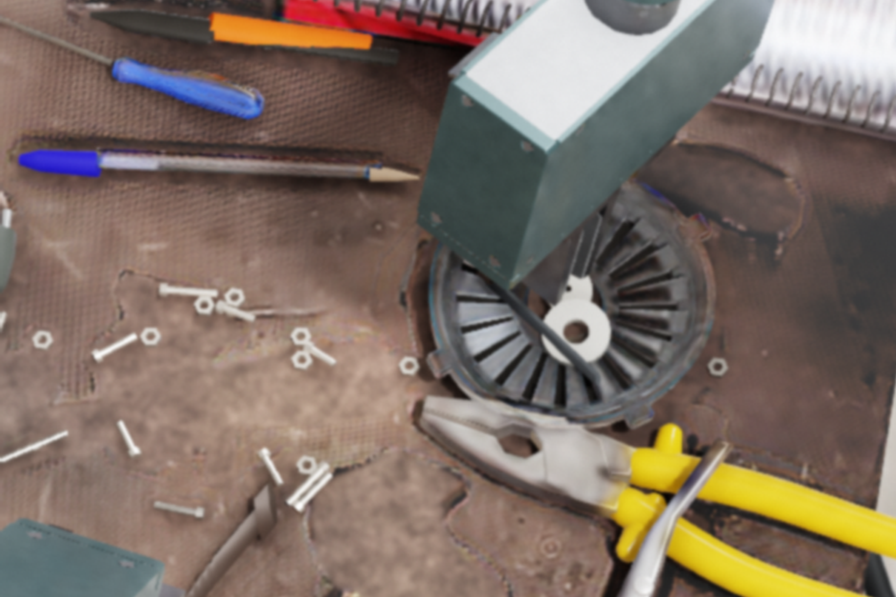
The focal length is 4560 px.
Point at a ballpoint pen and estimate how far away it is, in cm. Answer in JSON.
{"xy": [268, 166], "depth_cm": 177.5}
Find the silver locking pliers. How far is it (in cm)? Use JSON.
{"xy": [642, 570], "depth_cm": 169.0}
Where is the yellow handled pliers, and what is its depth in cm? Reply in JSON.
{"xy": [578, 459], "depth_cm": 172.0}
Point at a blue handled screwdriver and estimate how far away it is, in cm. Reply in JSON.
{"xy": [219, 100], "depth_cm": 178.3}
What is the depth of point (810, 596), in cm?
169.9
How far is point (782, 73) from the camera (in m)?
1.778
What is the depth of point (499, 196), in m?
1.578
